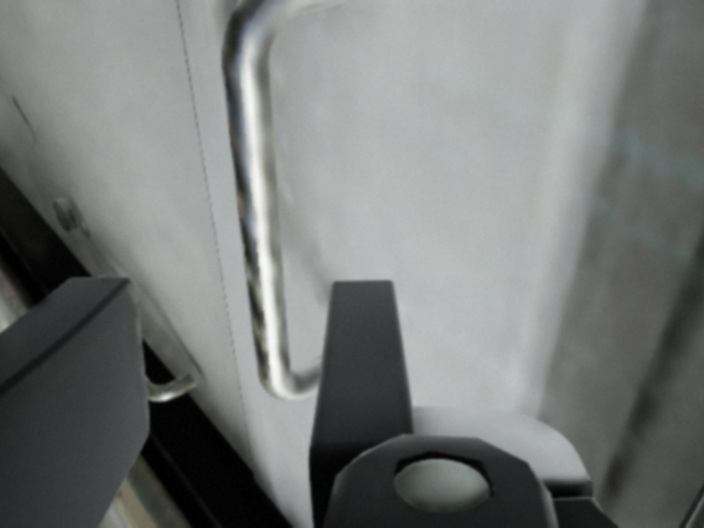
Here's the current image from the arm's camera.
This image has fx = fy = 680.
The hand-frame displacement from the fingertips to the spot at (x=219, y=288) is 43 mm to the left, 54 mm down and 186 mm forward.
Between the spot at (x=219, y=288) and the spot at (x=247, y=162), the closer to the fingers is the spot at (x=247, y=162).
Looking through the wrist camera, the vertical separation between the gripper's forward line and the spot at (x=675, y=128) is 26 mm up.
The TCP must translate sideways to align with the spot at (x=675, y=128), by 59 mm to the right.
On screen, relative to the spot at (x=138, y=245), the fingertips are lower.
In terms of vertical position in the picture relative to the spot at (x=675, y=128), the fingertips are further down.
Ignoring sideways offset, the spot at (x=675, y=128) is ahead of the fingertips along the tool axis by 20 mm.
